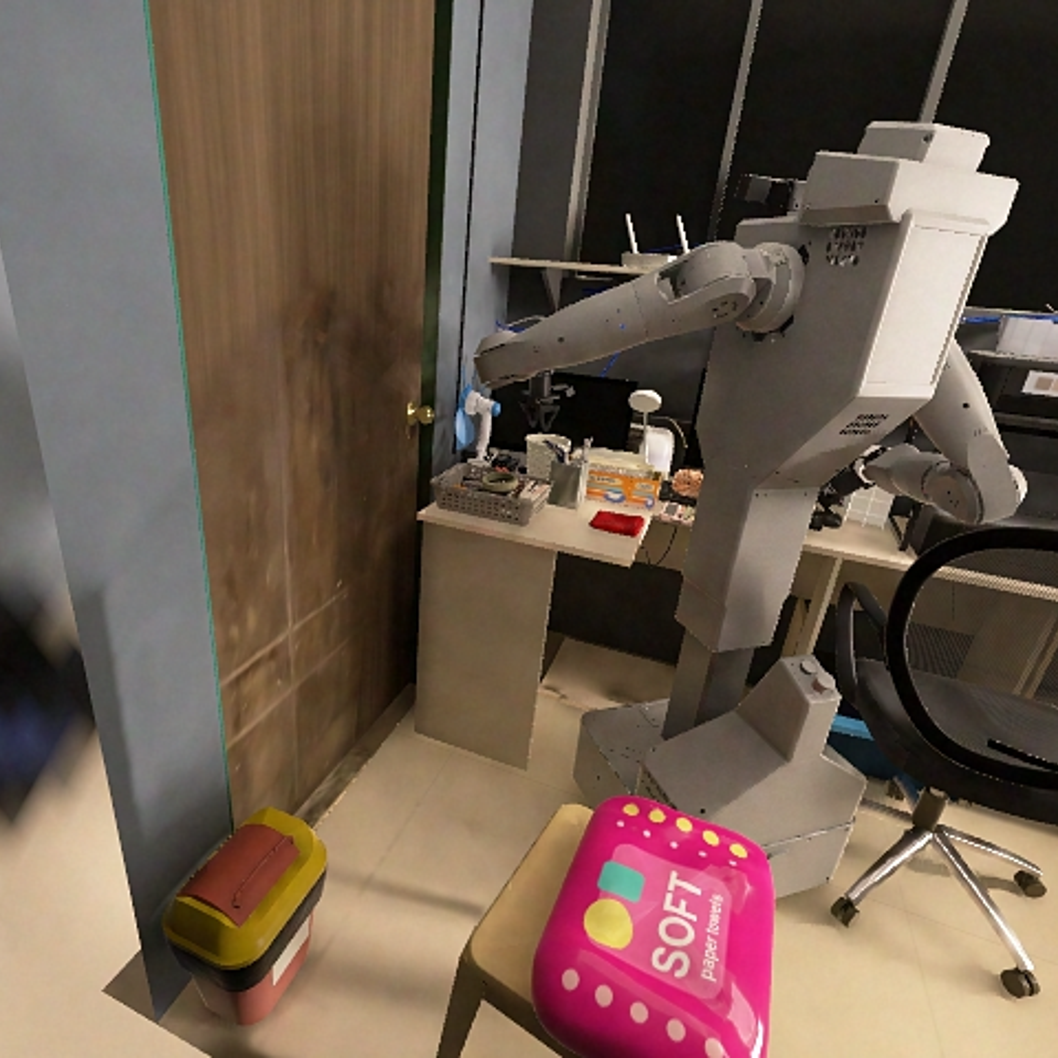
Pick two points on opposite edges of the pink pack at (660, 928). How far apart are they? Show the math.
Physical size ≈ 32.4 cm
Endpoints: (546, 924), (773, 933)
Size in pixels = √((773 - 546)² + (933 - 924)²) = 227 px
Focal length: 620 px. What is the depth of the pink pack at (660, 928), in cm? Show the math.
Depth = focal length · physical size / size in pixels = 620 · 32.4 / 227 = 88.5 cm
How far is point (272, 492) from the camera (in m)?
1.26
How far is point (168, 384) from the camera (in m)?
0.90
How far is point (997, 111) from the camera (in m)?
1.65
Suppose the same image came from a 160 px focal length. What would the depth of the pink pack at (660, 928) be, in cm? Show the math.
Depth = focal length · physical size / size in pixels = 160 · 32.4 / 227 = 22.8 cm
